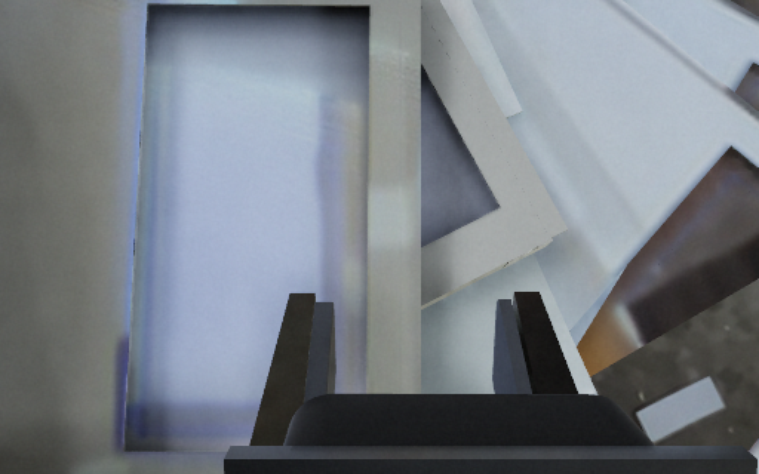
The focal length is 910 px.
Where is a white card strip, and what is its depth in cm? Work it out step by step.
Position in the image: (701, 403)
Endpoints: (671, 394), (687, 424)
Span in pixels = √((687 − 671)² + (424 − 394)²) = 34 px
Physical span ≈ 4.3 cm
Depth = focal length × physical span / span in pixels = 910 × 4.3 / 34 = 115.1 cm
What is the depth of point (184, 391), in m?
0.215
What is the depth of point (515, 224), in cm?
22.5
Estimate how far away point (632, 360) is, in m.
1.197
